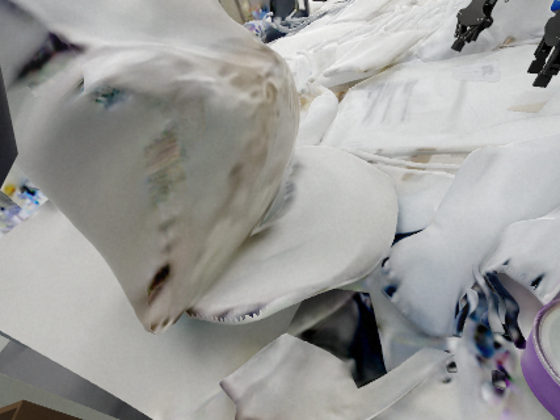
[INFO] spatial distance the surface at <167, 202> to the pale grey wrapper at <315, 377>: 22.2 centimeters.
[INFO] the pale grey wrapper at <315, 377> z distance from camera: 27.8 centimeters.
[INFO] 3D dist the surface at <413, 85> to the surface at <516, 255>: 52.0 centimeters.
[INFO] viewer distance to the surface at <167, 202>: 29.1 centimeters.
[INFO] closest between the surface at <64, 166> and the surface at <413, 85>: The surface at <64, 166>.
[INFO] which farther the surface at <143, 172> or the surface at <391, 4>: The surface at <391, 4>.
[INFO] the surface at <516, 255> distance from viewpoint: 29.1 centimeters.
